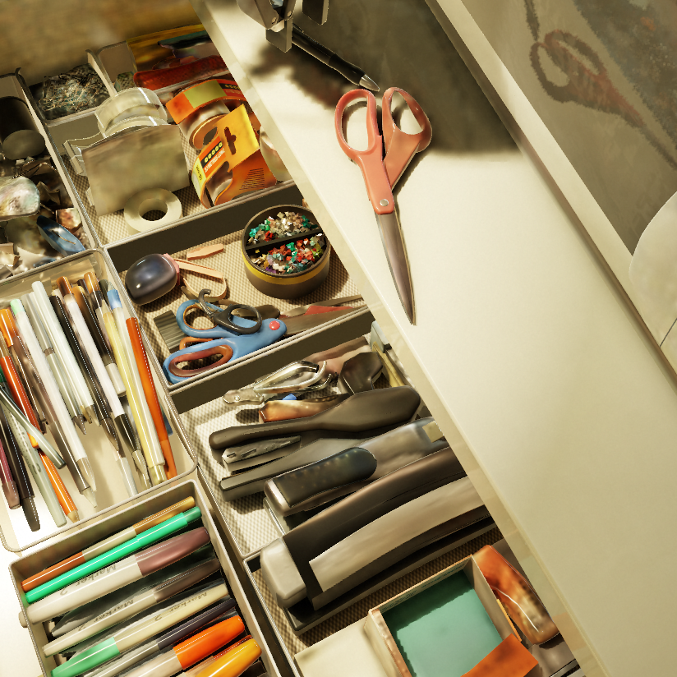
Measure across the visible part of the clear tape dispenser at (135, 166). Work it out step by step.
Real size: about 9.1 cm
Edges: (88, 183), (183, 150)
Apparent size = sqrt((183 - 88)^2 + (183 - 150)^2) = 101 px
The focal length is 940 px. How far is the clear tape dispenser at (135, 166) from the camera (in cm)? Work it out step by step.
Distance = focal length * real size / apparent size = 940 * 9.1 / 101 = 84.7 cm
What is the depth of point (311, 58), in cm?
78.4
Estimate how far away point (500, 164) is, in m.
0.756
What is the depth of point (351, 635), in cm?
71.5
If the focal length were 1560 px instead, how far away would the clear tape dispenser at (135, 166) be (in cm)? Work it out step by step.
Distance = focal length * real size / apparent size = 1560 * 9.1 / 101 = 140.6 cm
